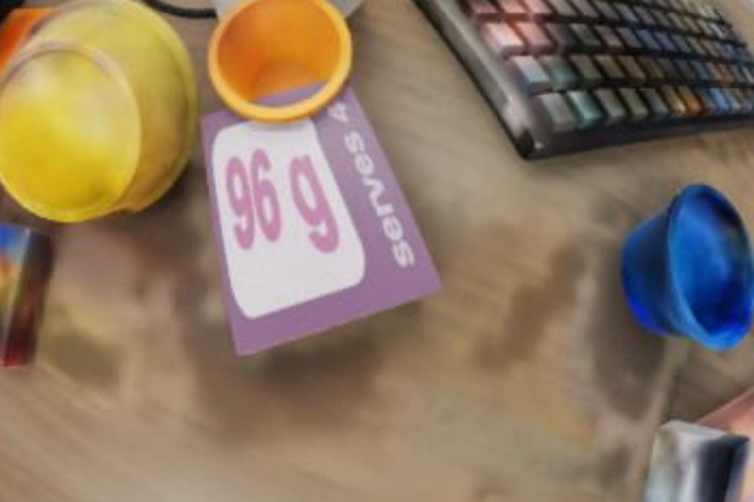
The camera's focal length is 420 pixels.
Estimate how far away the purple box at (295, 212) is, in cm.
14.6
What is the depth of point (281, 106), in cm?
14.5
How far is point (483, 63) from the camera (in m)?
0.167
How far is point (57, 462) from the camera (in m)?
0.164
